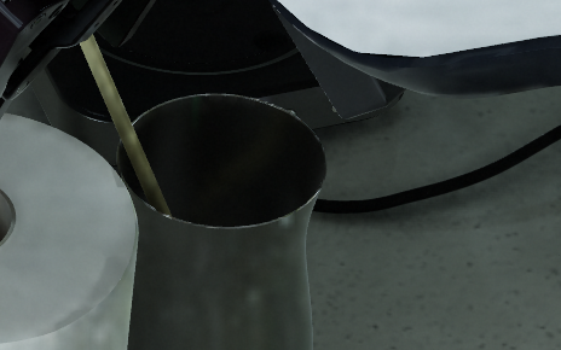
camera depth of the black power cord @ (422, 193) = 1353 mm
est. distance the surface at (154, 111) to the black power cord @ (422, 193) = 232 mm
the stick @ (149, 188) distance from viewpoint = 1143 mm
how much farther the surface at (385, 118) is than the surface at (7, 339) = 537 mm
